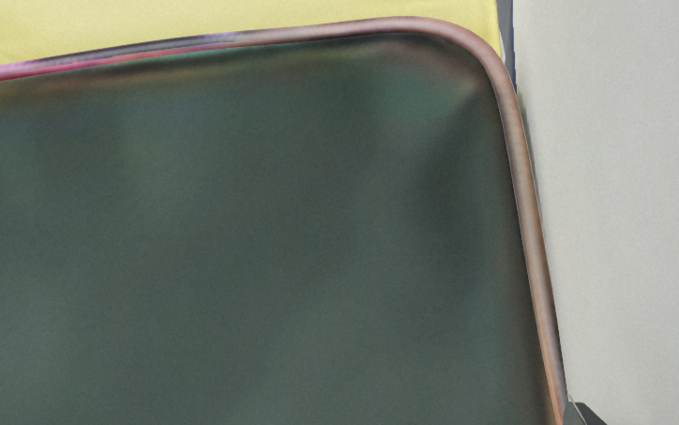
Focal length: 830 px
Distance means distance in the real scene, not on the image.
**How far do you reckon the point at (363, 130) is from the point at (271, 403)?**
63 mm

**Which is closer to where the photo was taken from, the point at (319, 407) or the point at (363, 130)?**
The point at (319, 407)

**Find the distance between the point at (89, 365) and the camera.**
167 mm

**Can you estimate how far the point at (279, 343) is from the point at (319, 407)?**
15 mm

**Which is the more faraway one, the point at (357, 97) or the point at (271, 403)?**
The point at (357, 97)

